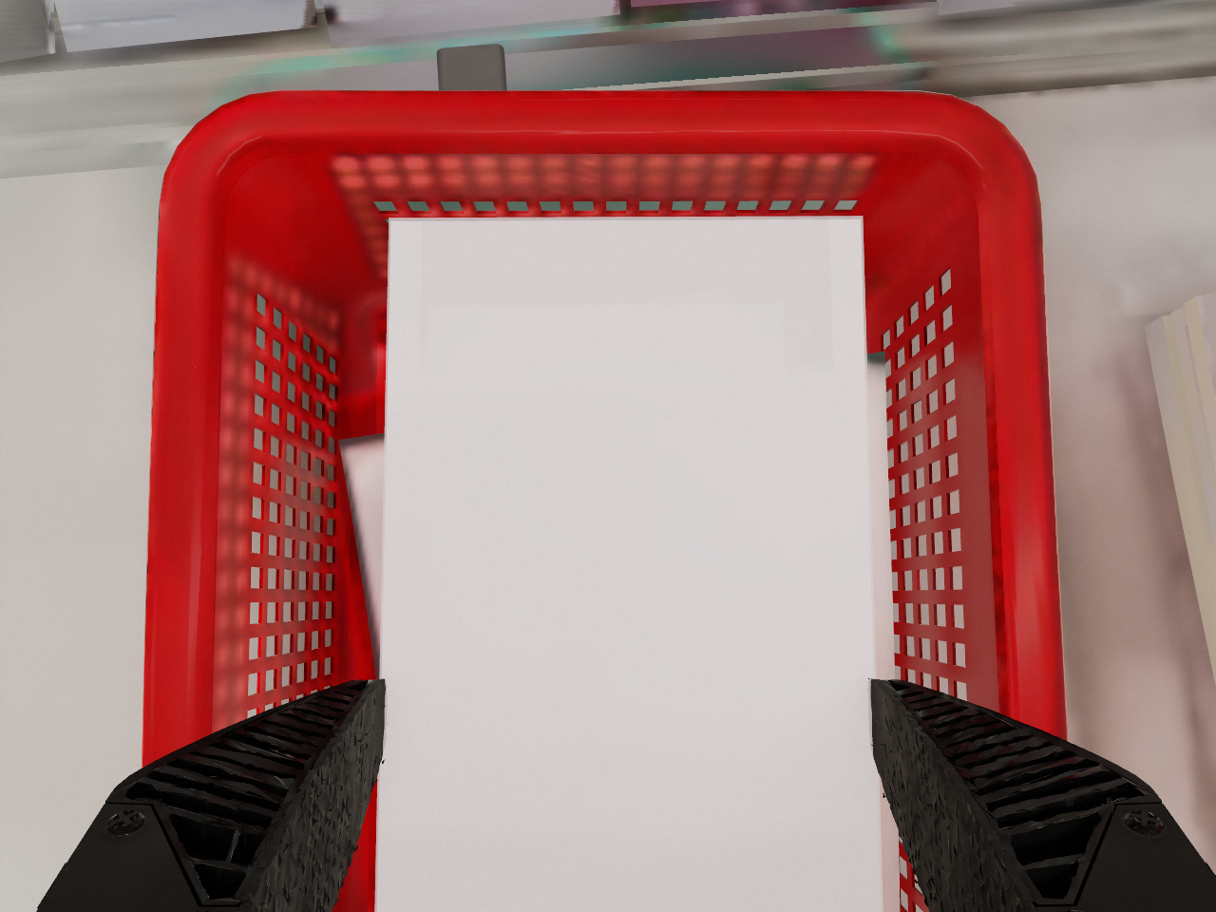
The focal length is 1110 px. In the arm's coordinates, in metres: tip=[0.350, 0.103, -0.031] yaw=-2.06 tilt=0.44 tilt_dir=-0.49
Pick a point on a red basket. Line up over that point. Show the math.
Red basket: pixel (278, 237)
Spot straight below the gripper: (622, 646)
Offset right in the image ≈ -0.080 m
Offset up in the image ≈ 0.095 m
Image right, in the arm's axes = (cos(yaw), sin(yaw)) = (cos(-2.06), sin(-2.06)) = (-0.470, -0.883)
Image up, in the arm's axes = (-sin(yaw), cos(yaw)) = (0.883, -0.470)
Move = offset right × image right + offset up × image up = -0.080 × (-0.470, -0.883) + 0.095 × (0.883, -0.470) = (0.121, 0.026) m
Target = tip + move = (0.350, 0.103) + (0.121, 0.026) = (0.471, 0.129) m
Distance to move = √(0.121² + 0.026²) = 0.124 m
Lined up already (within 0.02 m)? 0.124 ≥ 0.02, so no
